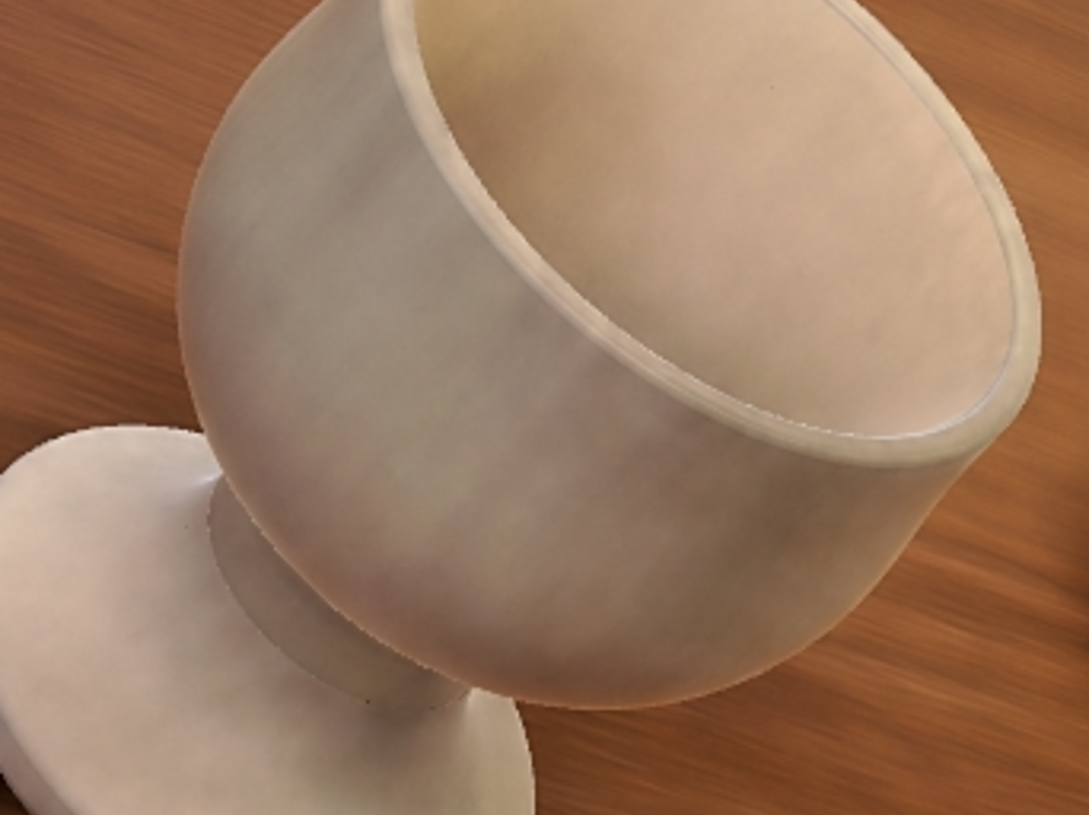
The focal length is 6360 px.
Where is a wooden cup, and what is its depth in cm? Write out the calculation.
Pixel: (683, 304)
Endpoints: (197, 178), (734, 684)
Apparent span = sqrt((734 - 197)**2 + (684 - 178)**2) = 738 px
True span ~ 4.3 cm
Depth = focal length * true span / apparent span = 6360 * 4.3 / 738 = 37.1 cm
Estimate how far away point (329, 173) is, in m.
0.362
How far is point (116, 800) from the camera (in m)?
0.387
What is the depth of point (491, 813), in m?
0.406
